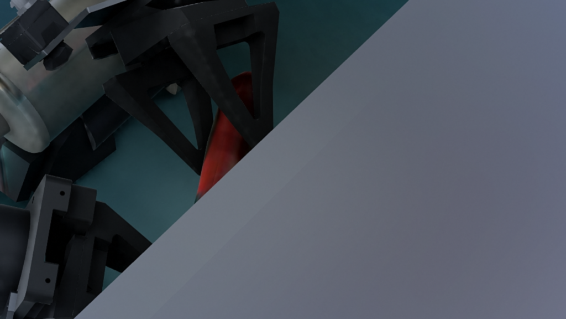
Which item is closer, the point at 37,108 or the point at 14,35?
the point at 14,35

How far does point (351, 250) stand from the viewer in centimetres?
44.3

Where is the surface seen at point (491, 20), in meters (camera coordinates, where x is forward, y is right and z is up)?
(0.499, 0.090, 0.060)

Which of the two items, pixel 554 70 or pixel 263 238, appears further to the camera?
pixel 554 70

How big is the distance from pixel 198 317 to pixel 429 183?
0.11 meters

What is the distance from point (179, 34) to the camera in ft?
2.03

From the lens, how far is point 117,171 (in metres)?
0.92

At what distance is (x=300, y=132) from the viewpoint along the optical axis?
1.526 feet

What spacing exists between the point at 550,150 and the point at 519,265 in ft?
0.18

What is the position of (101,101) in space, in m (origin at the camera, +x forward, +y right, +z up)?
(0.873, -0.136, 0.043)

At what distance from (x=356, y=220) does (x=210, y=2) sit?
0.22m

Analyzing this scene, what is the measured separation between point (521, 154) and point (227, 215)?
0.12 meters

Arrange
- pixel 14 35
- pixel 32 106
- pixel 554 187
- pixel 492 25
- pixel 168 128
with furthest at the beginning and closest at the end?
1. pixel 32 106
2. pixel 168 128
3. pixel 14 35
4. pixel 492 25
5. pixel 554 187

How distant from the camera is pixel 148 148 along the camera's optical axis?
929 mm

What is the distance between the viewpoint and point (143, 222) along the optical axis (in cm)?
89.8

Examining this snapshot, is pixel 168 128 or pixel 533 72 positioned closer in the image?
pixel 533 72

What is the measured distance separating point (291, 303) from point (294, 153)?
0.06 m

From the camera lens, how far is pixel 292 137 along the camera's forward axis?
46.4cm

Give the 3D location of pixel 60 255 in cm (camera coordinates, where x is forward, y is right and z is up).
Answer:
(61.7, -11.8, -5.1)

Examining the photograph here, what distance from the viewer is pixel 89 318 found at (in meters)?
0.42

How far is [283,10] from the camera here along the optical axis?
1.00 m

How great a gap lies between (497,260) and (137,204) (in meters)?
0.50

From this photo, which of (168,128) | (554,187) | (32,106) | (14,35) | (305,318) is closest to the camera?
(305,318)
